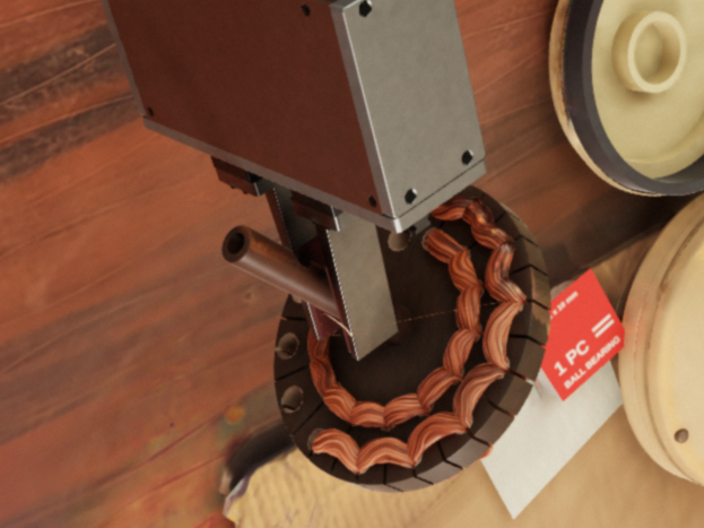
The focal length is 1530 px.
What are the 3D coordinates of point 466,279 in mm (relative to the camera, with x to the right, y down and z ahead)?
(45, 6, 604)

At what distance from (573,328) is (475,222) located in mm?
243

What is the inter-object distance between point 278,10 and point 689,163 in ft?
1.444

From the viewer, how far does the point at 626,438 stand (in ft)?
2.940

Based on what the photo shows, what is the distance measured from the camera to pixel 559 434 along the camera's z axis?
33.83 inches

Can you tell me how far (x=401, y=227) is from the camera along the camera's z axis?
1.647ft

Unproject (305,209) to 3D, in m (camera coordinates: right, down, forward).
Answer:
(-0.017, -0.019, 0.548)

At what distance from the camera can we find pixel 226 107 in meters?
0.546

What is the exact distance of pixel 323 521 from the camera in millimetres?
779

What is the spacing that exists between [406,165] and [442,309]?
0.130 m

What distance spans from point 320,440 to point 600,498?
1.048 ft

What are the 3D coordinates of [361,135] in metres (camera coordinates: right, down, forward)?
(0.003, -0.041, 0.487)

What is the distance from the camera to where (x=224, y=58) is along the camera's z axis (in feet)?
1.733

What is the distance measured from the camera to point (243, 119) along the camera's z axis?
1.775 ft

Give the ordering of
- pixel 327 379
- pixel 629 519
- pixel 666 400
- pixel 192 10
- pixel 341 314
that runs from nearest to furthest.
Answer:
pixel 192 10
pixel 341 314
pixel 327 379
pixel 666 400
pixel 629 519

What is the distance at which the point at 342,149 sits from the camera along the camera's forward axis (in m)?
0.500

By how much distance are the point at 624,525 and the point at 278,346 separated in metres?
0.333

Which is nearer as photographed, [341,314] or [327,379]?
[341,314]

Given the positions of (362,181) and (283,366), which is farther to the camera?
(283,366)

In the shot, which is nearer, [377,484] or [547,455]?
[377,484]

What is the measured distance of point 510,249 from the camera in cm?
59.7

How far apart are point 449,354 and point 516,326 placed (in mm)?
29

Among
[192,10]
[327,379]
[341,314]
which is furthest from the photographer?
[327,379]
